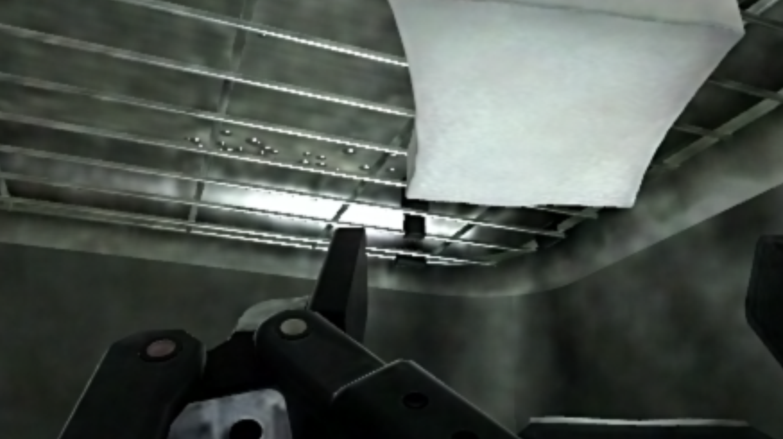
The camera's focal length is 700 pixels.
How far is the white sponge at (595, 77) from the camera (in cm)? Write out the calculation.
Real span ≈ 6.9 cm
Edge pixels: (406, 61), (698, 87)
Span in the image = √((698 − 406)² + (87 − 61)²) = 293 px
Depth = focal length × real span / span in the image = 700 × 6.9 / 293 = 16.5 cm
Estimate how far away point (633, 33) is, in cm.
14.9
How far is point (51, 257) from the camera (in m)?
0.315
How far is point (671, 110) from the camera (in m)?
0.176
